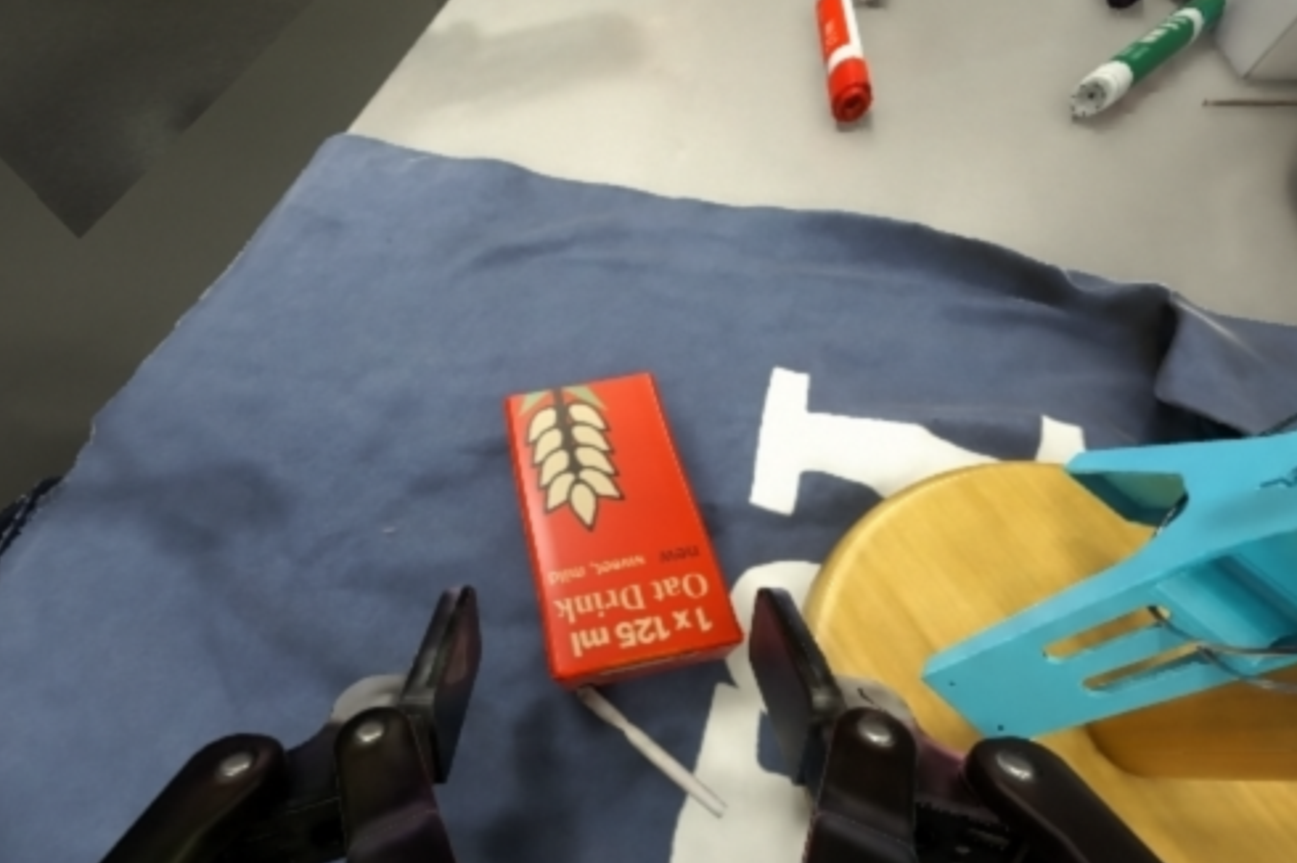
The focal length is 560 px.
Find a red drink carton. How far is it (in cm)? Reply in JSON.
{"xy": [668, 583], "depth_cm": 14.3}
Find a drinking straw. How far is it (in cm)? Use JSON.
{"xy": [697, 792], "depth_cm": 14.7}
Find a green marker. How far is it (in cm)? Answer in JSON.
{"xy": [1176, 35], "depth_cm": 28.1}
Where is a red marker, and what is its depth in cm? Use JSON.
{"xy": [843, 43], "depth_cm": 28.1}
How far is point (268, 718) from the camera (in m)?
0.161
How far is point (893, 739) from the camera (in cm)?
8.7
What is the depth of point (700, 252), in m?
0.241
